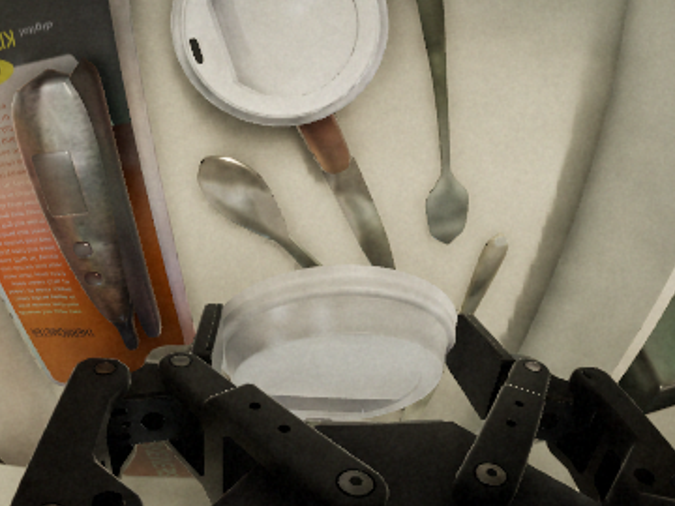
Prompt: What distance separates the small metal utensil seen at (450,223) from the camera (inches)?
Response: About 10.3 in.

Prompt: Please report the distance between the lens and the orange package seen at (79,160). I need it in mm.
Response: The depth is 183 mm.

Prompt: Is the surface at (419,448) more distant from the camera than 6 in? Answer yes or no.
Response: No.

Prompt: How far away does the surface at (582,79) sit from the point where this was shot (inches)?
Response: The camera is 8.7 in from the surface at (582,79).

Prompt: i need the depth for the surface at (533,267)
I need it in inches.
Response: Its depth is about 11.7 in.

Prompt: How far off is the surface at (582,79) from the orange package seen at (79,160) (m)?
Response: My estimate is 0.259 m.

